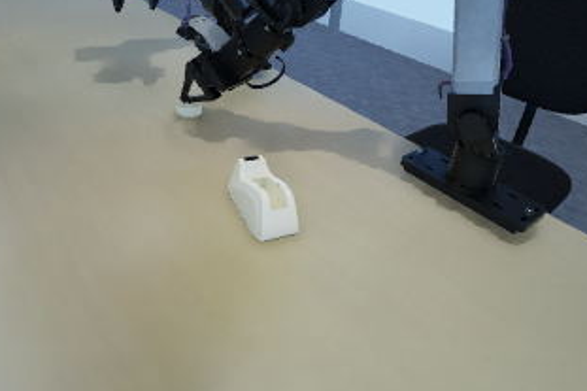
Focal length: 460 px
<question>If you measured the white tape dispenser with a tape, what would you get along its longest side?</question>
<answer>0.121 meters.</answer>
